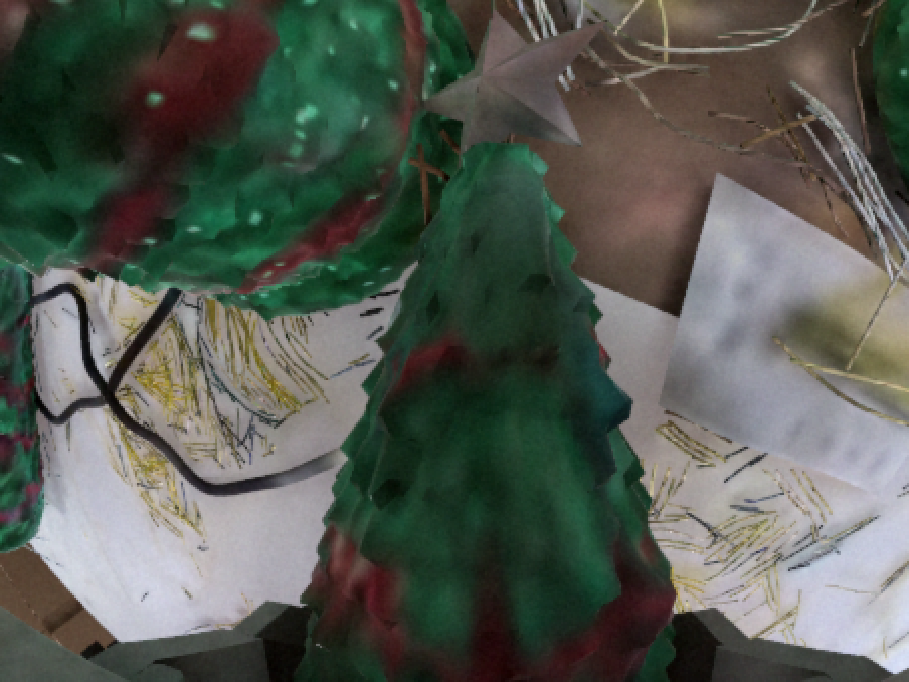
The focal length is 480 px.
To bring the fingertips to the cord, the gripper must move 0.20 metres left, 0.03 metres up and 0.09 metres forward.
